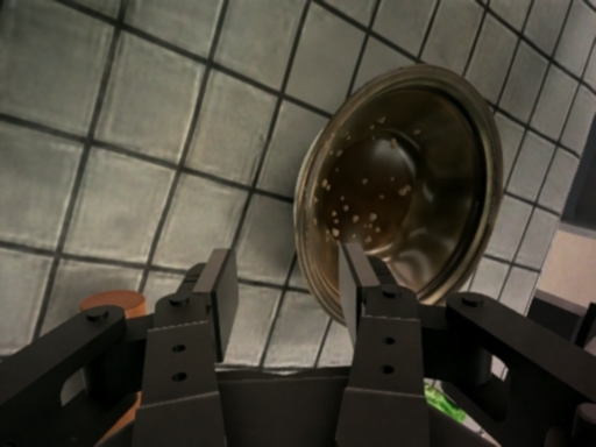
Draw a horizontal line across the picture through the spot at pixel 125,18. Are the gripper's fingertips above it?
No.

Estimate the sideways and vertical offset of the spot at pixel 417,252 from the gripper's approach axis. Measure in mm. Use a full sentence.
To center the spot at pixel 417,252 on the tool axis, the gripper moves 75 mm to the right and 31 mm down.

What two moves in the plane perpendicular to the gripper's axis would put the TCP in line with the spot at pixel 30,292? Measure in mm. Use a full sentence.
To center the spot at pixel 30,292 on the tool axis, the gripper moves 104 mm to the left and 18 mm down.

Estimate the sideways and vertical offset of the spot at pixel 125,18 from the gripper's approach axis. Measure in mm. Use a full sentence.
In the gripper frame, pointing the fingers straight at the spot at pixel 125,18 calls for a shift of 63 mm to the left and 87 mm up.

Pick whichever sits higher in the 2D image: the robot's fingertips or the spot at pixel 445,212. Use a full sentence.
In the 2D image, the spot at pixel 445,212 appears higher than the robot's fingertips.

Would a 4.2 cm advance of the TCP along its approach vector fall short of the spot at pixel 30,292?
no

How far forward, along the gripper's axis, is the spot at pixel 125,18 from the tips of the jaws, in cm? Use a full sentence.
Along the gripper's pointing direction, the spot at pixel 125,18 lies ahead of the fingertips by 5.3 cm.

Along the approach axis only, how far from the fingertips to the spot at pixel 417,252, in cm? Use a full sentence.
The approach-axis offset between the TCP and the spot at pixel 417,252 is 10.5 cm.

